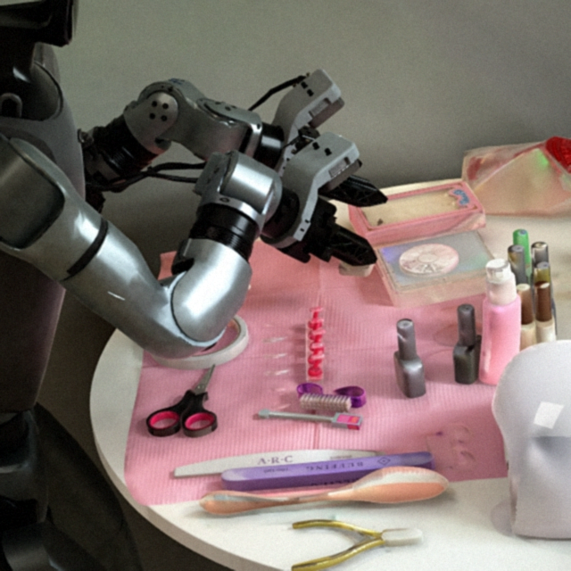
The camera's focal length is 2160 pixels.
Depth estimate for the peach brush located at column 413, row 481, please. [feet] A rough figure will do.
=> 6 ft
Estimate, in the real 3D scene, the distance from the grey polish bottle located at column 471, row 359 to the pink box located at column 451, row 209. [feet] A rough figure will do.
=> 1 ft
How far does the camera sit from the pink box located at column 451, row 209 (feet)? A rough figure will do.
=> 7 ft
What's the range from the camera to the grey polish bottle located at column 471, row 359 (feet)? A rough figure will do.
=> 6 ft
